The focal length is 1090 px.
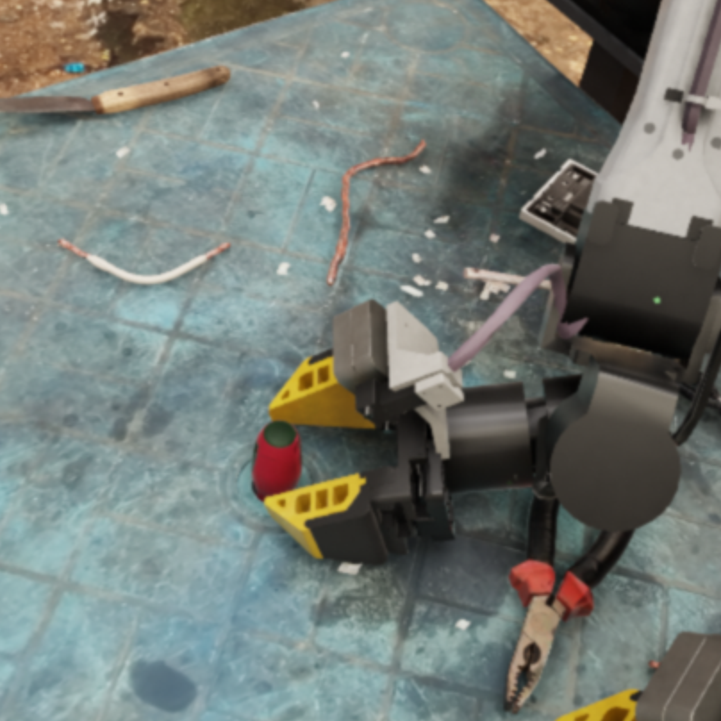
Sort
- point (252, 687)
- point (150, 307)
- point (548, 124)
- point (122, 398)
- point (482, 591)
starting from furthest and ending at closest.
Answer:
point (548, 124) → point (150, 307) → point (122, 398) → point (482, 591) → point (252, 687)

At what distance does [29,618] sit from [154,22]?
1.71m

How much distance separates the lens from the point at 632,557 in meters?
0.62

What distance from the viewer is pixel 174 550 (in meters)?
0.60

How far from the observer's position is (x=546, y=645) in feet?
1.87

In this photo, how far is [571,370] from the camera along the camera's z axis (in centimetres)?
70.4

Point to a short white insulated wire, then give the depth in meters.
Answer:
(227,245), 0.737 meters

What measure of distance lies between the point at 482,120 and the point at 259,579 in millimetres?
426

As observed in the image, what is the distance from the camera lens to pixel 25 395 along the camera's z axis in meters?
0.65

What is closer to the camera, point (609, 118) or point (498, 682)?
point (498, 682)

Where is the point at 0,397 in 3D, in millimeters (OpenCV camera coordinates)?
(-217, 22, 648)

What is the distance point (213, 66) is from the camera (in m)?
0.84

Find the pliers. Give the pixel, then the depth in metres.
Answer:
[541,536], 0.607 metres

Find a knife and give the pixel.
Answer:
(195, 81)

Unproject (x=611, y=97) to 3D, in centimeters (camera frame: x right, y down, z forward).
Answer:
(21.7, -22.9, 96.0)

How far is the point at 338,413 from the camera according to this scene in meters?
0.63

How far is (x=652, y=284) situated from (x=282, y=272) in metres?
0.27

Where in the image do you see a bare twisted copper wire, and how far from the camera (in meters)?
[388,159], 0.803 meters

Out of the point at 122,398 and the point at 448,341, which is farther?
the point at 448,341

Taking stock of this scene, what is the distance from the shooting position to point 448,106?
2.812 feet

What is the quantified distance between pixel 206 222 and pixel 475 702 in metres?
0.37
